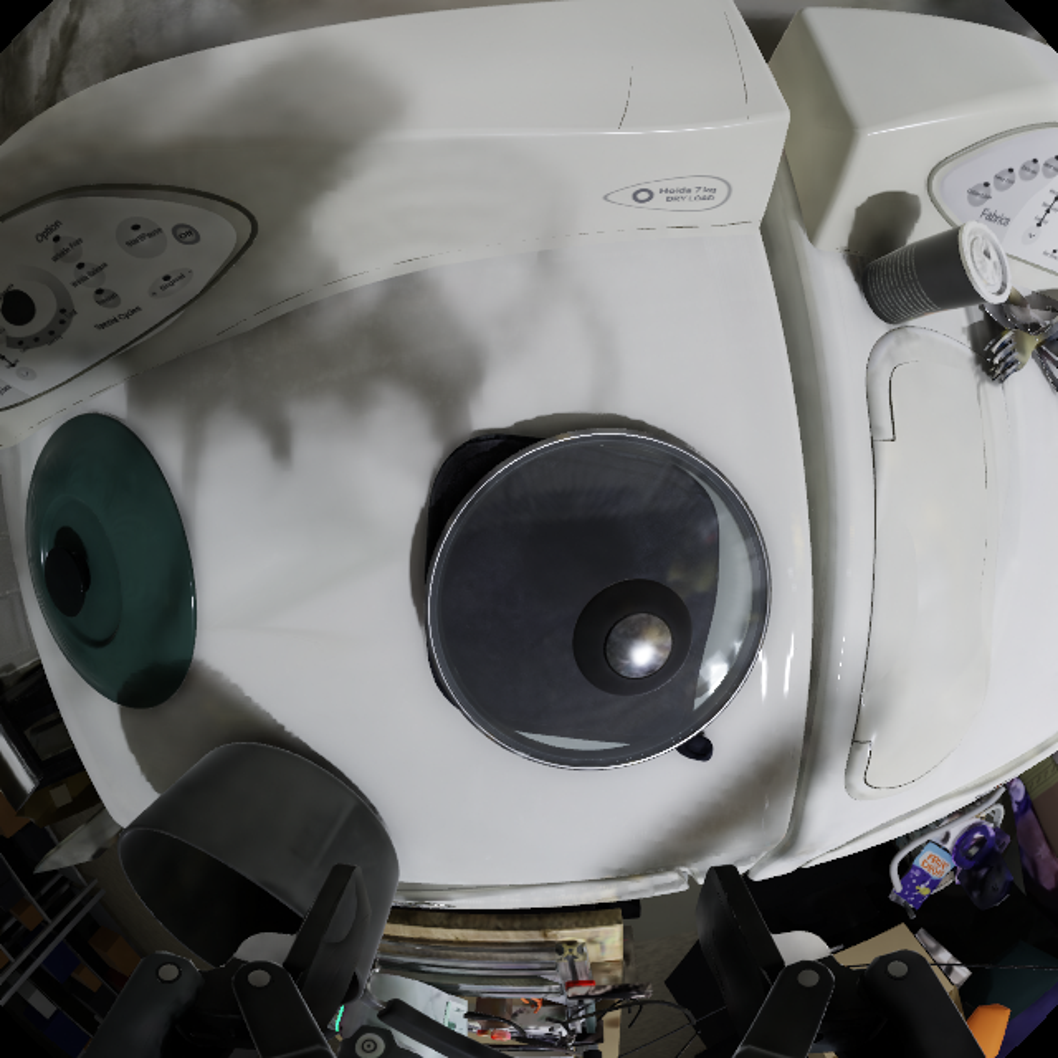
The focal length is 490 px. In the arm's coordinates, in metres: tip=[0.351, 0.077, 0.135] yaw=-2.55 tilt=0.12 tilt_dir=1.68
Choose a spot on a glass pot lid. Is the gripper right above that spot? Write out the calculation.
Glass pot lid: pixel (629, 569)
Going straight down, the gripper lands at: (543, 679)
Error right in the picture: about 0.039 m
Error up in the picture: about 0.054 m
Picture right, in the arm's axes = (cos(yaw), sin(yaw)) = (cos(-2.55), sin(-2.55)) = (-0.830, -0.558)
Picture up, in the arm's axes = (-sin(yaw), cos(yaw)) = (0.558, -0.830)
Move = error right * picture right + error up * picture up = 0.039 * (-0.830, -0.558) + 0.054 * (0.558, -0.830) = (-0.002, -0.067) m
Target = tip + move = (0.351, 0.077) + (-0.002, -0.067) = (0.349, 0.010) m
Distance to move = sqrt((-0.002)^2 + (-0.067)^2) = 0.067 m
Lined up (within 0.02 m)? 0.067 >= 0.02, so no
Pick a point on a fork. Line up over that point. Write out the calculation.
Fork: pixel (1019, 343)
Going straight down, the gripper lands at: (543, 679)
Error right in the picture: about 0.324 m
Error up in the picture: about 0.200 m
Picture right, in the arm's axes = (cos(yaw), sin(yaw)) = (cos(-2.55), sin(-2.55)) = (-0.830, -0.558)
Picture up, in the arm's axes = (-sin(yaw), cos(yaw)) = (0.558, -0.830)
Move = error right * picture right + error up * picture up = 0.324 * (-0.830, -0.558) + 0.200 * (0.558, -0.830) = (-0.157, -0.347) m
Target = tip + move = (0.351, 0.077) + (-0.157, -0.347) = (0.194, -0.270) m
Distance to move = sqrt((-0.157)^2 + (-0.347)^2) = 0.381 m
Lined up to begin with (within 0.02 m)? 0.381 >= 0.02, so no
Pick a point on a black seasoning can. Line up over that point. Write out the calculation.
Black seasoning can: pixel (893, 280)
Going straight down, the gripper lands at: (543, 679)
Error right in the picture: about 0.189 m
Error up in the picture: about 0.210 m
Picture right, in the arm's axes = (cos(yaw), sin(yaw)) = (cos(-2.55), sin(-2.55)) = (-0.830, -0.558)
Picture up, in the arm's axes = (-sin(yaw), cos(yaw)) = (0.558, -0.830)
Move = error right * picture right + error up * picture up = 0.189 * (-0.830, -0.558) + 0.210 * (0.558, -0.830) = (-0.040, -0.280) m
Target = tip + move = (0.351, 0.077) + (-0.040, -0.280) = (0.311, -0.203) m
Distance to move = sqrt((-0.040)^2 + (-0.280)^2) = 0.283 m
Lined up to begin with (within 0.02 m)? 0.283 >= 0.02, so no
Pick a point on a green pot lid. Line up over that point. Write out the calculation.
Green pot lid: pixel (129, 546)
Going straight down, the gripper lands at: (543, 679)
Error right in the picture: about -0.283 m
Error up in the picture: about 0.058 m
Picture right, in the arm's axes = (cos(yaw), sin(yaw)) = (cos(-2.55), sin(-2.55)) = (-0.830, -0.558)
Picture up, in the arm's axes = (-sin(yaw), cos(yaw)) = (0.558, -0.830)
Move = error right * picture right + error up * picture up = -0.283 * (-0.830, -0.558) + 0.058 * (0.558, -0.830) = (0.267, 0.110) m
Target = tip + move = (0.351, 0.077) + (0.267, 0.110) = (0.618, 0.187) m
Distance to move = sqrt(0.267^2 + 0.110^2) = 0.289 m
Lined up to begin with (within 0.02 m)? 0.289 >= 0.02, so no
